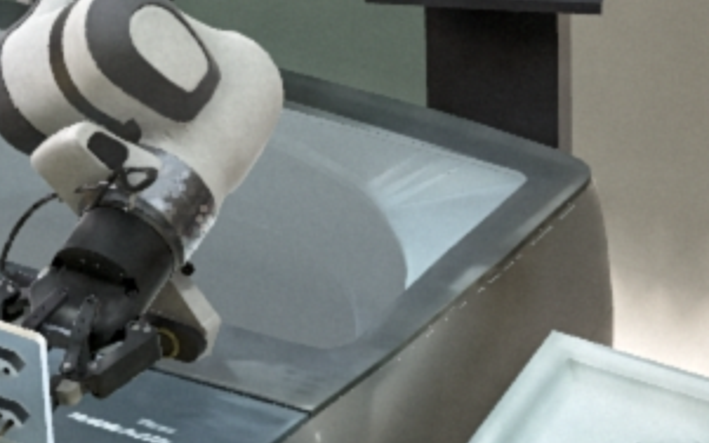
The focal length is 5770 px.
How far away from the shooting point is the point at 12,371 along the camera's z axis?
12.953ft

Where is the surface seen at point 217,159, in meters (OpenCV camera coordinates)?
(-0.098, -0.045, 4.116)

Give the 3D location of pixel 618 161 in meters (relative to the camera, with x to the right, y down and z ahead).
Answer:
(0.262, -0.060, 5.742)

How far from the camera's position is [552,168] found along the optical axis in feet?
15.14

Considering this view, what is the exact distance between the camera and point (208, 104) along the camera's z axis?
412.0cm

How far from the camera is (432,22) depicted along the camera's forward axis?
16.119 feet

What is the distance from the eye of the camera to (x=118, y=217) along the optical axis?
406.3 cm

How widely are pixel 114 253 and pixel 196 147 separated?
113mm

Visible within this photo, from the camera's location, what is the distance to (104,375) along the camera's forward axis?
13.126 ft

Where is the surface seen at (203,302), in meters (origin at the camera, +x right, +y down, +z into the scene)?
(-0.108, 0.058, 4.127)

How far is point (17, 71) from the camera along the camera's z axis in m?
4.15

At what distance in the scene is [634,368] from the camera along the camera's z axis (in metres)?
4.42

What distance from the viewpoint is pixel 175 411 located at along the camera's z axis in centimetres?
425.6

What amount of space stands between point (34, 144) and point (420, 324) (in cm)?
37.0
